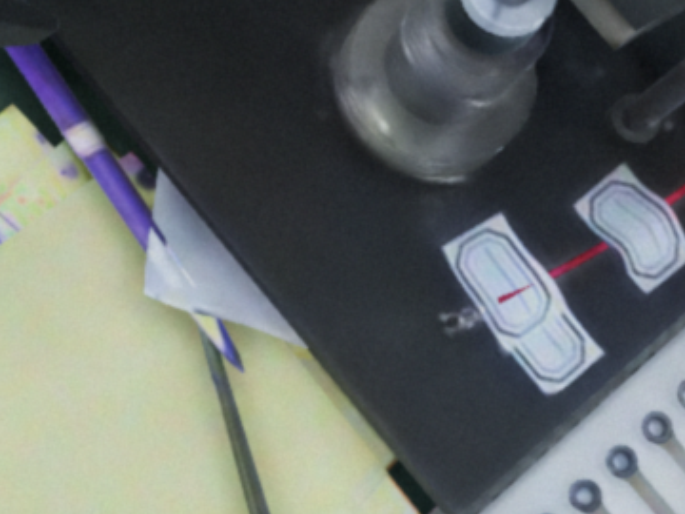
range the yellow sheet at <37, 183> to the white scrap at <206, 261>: 5.6 centimetres.
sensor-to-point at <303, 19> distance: 48.4 centimetres.
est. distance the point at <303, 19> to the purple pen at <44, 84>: 8.2 centimetres.
